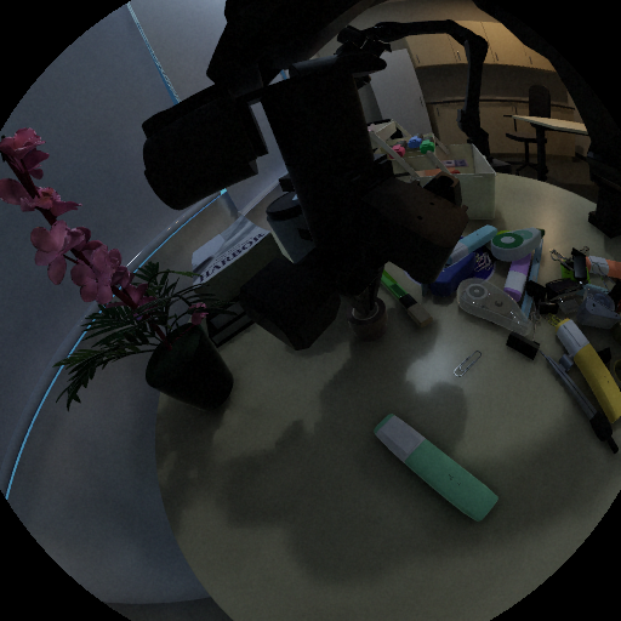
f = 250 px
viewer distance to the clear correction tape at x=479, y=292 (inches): 8.3
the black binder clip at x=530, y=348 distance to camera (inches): 6.1
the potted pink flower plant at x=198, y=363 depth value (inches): 8.7
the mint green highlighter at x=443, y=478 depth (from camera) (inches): 4.8
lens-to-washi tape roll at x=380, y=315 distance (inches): 9.0
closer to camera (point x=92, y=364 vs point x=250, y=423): point x=92, y=364
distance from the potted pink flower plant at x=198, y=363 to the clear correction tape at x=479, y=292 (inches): 11.4
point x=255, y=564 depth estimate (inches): 4.7
